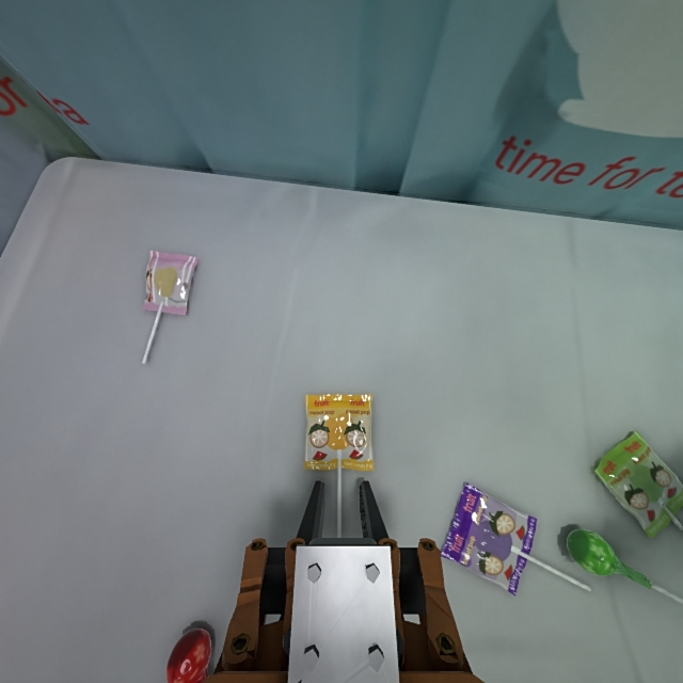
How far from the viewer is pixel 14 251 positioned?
25.0cm

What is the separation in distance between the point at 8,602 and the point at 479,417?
0.395 metres

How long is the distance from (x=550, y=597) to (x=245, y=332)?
322mm

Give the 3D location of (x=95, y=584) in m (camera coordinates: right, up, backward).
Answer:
(-0.188, -0.185, -0.190)

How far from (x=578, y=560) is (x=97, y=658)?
1.167 feet

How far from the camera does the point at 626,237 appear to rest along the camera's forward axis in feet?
0.834

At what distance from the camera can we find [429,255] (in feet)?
0.819

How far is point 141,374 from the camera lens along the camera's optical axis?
0.224 meters

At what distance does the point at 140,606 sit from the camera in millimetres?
187

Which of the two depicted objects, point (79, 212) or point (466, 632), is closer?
point (466, 632)

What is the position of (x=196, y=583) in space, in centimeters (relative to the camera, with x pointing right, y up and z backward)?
(-11.1, -18.5, -19.1)

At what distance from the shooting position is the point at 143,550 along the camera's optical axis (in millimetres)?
195

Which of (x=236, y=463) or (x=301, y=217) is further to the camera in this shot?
(x=301, y=217)

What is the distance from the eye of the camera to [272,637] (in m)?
0.086

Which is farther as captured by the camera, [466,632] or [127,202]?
[127,202]

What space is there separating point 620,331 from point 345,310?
258 millimetres

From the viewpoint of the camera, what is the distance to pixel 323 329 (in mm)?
233
